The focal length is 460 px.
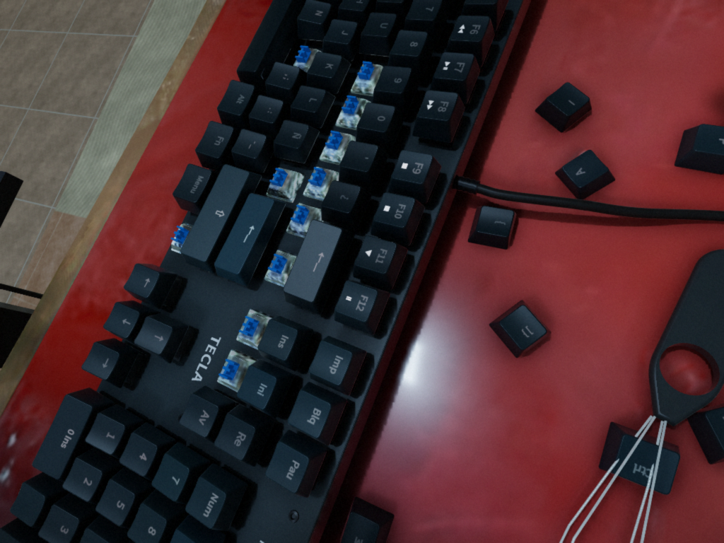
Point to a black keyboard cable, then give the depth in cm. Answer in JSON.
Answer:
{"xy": [611, 208], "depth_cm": 18.5}

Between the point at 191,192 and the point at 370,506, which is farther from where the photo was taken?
the point at 191,192

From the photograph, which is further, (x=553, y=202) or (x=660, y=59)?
(x=660, y=59)

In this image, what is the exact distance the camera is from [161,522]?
0.170 metres

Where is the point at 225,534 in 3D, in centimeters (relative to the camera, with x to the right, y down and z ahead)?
(-5.3, 10.1, 17.5)

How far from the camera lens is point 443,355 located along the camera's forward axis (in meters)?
0.198

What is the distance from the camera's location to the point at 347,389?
16.9cm

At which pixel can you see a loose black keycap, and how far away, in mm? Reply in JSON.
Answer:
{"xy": [590, 179], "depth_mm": 194}

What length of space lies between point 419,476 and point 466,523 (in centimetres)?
2.4

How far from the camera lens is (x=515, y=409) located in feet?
0.604

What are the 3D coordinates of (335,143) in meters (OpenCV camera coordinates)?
(-0.012, -0.059, 0.211)

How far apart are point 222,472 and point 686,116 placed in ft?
0.807

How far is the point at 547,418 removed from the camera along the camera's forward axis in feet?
0.590

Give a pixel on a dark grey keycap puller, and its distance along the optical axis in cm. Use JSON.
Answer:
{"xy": [705, 288], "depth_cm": 17.2}

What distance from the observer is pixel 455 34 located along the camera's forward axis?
196mm

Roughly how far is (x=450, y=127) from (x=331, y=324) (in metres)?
0.095

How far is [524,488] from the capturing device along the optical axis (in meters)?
0.175

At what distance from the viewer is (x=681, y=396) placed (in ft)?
0.526

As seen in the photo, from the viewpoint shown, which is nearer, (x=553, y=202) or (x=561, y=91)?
(x=553, y=202)

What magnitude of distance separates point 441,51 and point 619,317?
14.4 centimetres
